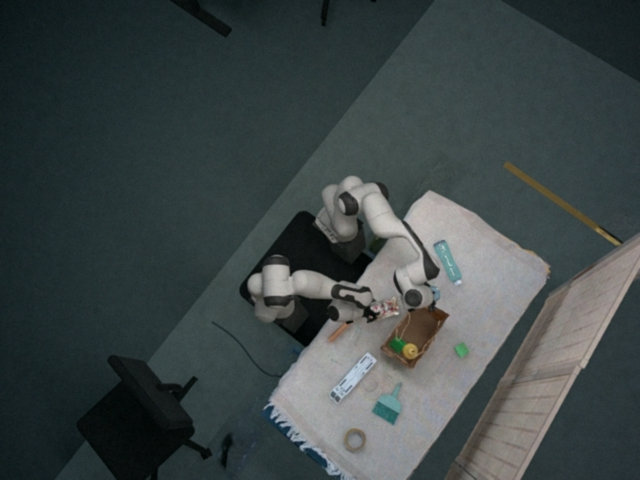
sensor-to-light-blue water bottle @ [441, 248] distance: 3.3 metres
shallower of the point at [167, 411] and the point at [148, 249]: the point at [167, 411]
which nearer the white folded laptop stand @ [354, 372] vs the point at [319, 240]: the white folded laptop stand @ [354, 372]
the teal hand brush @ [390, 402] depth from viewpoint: 3.2 metres
